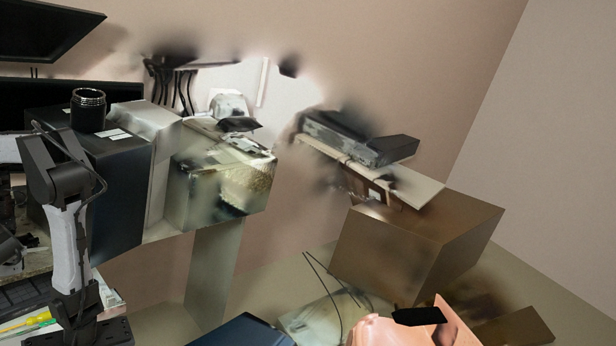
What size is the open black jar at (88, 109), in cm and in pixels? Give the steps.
Physical span ≈ 11.4 cm
Opposite edges: (88, 87), (88, 133)
Span in the image = 133 − 87 = 46 px
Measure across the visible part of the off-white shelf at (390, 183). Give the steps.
Physical span ≈ 56.0 cm
Opposite edges: (346, 185), (441, 182)
Span in the image = √((441 − 346)² + (185 − 182)²) = 95 px
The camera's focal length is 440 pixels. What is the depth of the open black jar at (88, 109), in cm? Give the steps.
Distance = focal length × physical span / span in the image = 440 × 11.4 / 46 = 109.0 cm
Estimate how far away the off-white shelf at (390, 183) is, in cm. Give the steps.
Distance = focal length × physical span / span in the image = 440 × 56.0 / 95 = 259.4 cm
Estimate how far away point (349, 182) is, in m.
2.679
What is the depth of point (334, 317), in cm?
227.0
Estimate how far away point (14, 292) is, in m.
1.131
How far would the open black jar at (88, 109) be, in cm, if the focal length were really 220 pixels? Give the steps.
Distance = focal length × physical span / span in the image = 220 × 11.4 / 46 = 54.5 cm
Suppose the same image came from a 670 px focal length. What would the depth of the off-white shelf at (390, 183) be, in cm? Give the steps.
Distance = focal length × physical span / span in the image = 670 × 56.0 / 95 = 394.9 cm
